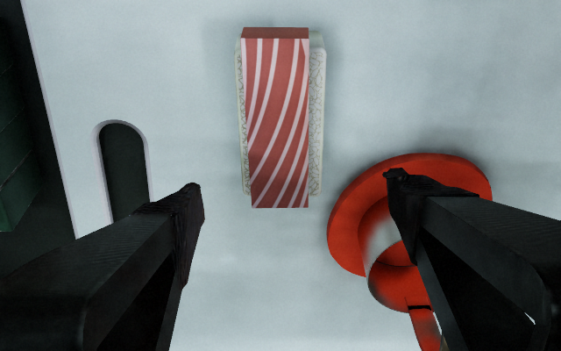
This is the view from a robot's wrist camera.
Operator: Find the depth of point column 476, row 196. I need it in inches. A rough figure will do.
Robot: 5 in
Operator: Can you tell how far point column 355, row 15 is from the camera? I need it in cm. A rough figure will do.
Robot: 19 cm
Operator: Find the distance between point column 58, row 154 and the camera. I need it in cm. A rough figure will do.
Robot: 23 cm
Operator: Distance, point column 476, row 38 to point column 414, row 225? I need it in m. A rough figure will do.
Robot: 0.11 m
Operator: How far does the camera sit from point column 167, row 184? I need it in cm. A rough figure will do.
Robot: 24 cm
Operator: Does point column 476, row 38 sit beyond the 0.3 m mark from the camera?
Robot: no
